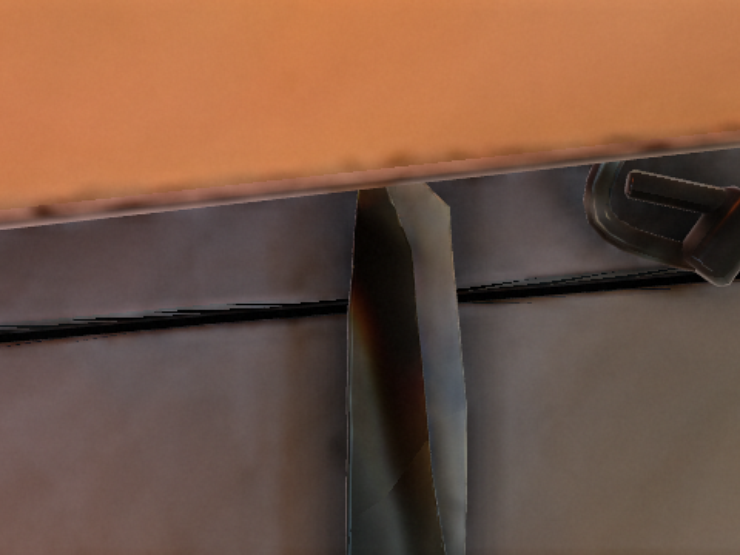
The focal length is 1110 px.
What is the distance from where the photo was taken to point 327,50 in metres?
0.11

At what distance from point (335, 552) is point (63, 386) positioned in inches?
1.85

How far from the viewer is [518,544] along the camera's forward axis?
161 mm

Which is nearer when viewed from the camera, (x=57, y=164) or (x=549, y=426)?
(x=57, y=164)

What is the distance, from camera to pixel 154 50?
11.0 cm

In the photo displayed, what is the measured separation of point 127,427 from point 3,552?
0.03 m

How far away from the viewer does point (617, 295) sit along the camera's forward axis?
6.63 inches

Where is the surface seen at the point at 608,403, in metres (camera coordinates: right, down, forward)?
(0.035, 0.019, 0.165)

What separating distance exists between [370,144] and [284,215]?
63 mm

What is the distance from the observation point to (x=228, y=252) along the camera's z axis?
16.9 centimetres

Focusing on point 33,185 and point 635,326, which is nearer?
point 33,185

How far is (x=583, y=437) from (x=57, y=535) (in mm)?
78

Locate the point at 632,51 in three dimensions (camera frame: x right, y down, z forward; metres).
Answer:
(0.026, -0.022, 0.110)

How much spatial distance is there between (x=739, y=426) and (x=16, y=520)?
107 millimetres

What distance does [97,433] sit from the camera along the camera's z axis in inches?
6.43

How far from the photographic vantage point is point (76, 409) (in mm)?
164

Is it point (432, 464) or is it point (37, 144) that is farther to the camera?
point (432, 464)

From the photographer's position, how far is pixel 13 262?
0.17 metres

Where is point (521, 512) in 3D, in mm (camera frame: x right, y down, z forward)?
(22, 34, 162)

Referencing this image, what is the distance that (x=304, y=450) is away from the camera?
163 millimetres
